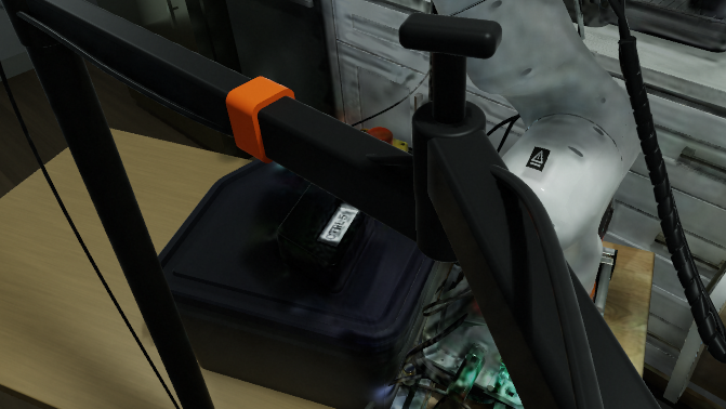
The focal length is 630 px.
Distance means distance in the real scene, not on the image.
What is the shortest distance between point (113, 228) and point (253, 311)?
0.269m

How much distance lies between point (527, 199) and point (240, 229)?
75.5 cm

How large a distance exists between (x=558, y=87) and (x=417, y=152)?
0.469 m

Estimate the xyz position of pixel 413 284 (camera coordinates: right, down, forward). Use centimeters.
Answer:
(6.3, 9.8, 77.1)

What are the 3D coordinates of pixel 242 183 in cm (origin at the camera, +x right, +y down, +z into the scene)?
(-18.0, -3.2, 94.5)

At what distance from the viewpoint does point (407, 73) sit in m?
1.667

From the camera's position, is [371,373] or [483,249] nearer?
[483,249]

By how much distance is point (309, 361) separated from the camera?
0.799m

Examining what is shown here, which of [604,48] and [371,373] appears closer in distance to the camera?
[371,373]

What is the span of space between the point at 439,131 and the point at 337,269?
571 millimetres

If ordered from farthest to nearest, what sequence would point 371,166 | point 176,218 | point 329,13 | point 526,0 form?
point 329,13, point 176,218, point 526,0, point 371,166

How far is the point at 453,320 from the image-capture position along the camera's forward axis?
835 mm

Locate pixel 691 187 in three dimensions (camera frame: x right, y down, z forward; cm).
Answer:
(65.4, -3.3, 123.3)

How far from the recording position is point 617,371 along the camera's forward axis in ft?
0.394

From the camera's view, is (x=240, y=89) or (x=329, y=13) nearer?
(x=240, y=89)

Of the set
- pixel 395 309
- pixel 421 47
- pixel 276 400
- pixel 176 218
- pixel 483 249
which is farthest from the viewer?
pixel 176 218

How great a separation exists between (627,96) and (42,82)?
535mm

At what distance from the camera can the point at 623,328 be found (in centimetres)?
95.1

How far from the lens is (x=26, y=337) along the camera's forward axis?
100.5 centimetres

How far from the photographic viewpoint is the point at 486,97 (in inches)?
59.71

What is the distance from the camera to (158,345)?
62.5 centimetres

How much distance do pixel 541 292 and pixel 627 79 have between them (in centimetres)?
28.3

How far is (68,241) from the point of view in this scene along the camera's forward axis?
3.833ft
